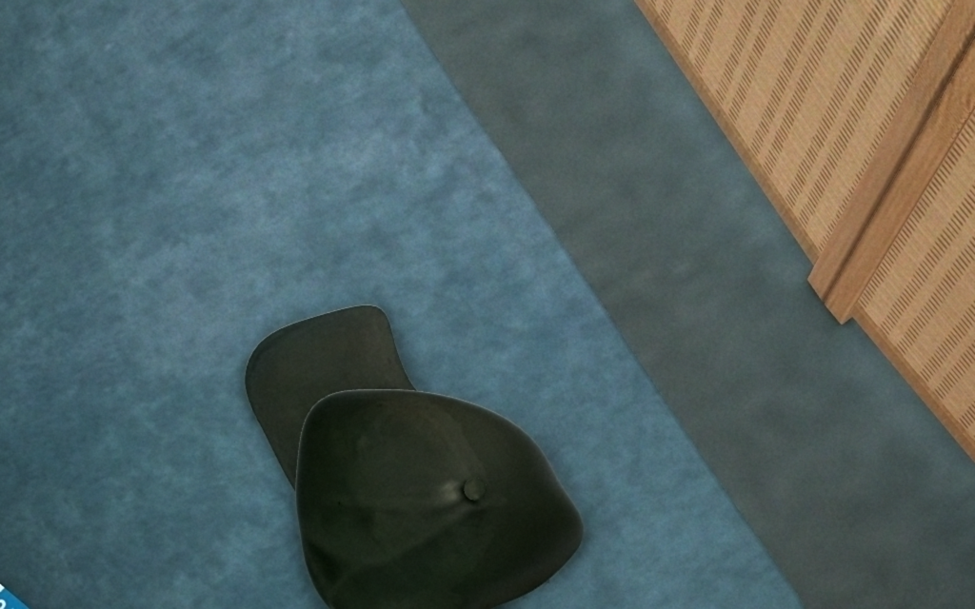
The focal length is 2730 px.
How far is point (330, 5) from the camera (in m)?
2.154
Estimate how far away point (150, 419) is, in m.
2.060
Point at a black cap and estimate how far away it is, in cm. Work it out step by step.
Position in the image: (451, 500)
Edges: (295, 499), (514, 423)
Apparent span = √((514 - 295)² + (499 - 423)²) = 232 px
Physical span ≈ 17.3 cm
Distance = focal length · physical span / apparent span = 2730 · 17.3 / 232 = 203.6 cm
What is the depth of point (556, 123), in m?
2.897
